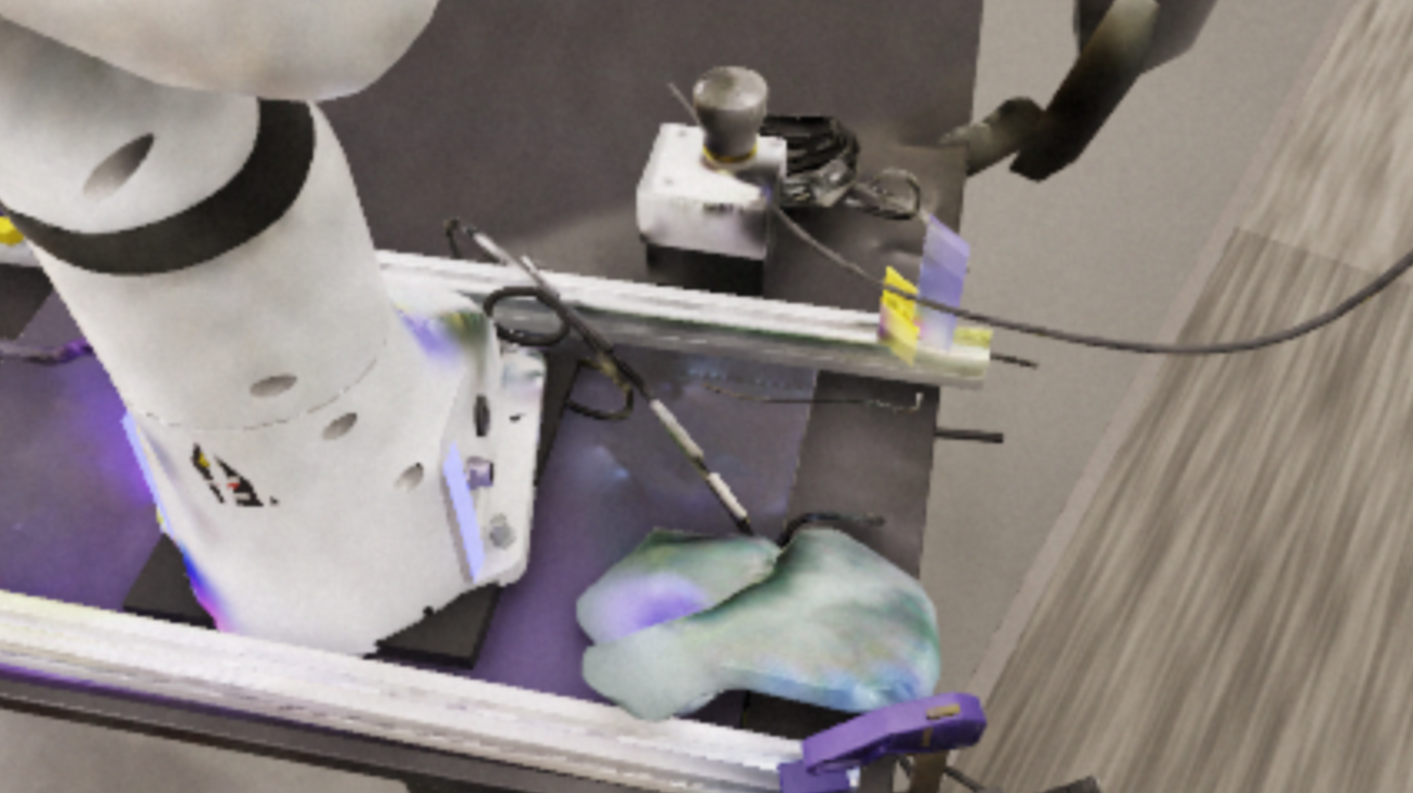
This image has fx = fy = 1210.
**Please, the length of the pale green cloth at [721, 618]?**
Approximately 0.164 m.

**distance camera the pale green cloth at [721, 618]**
Approximately 0.539 m.

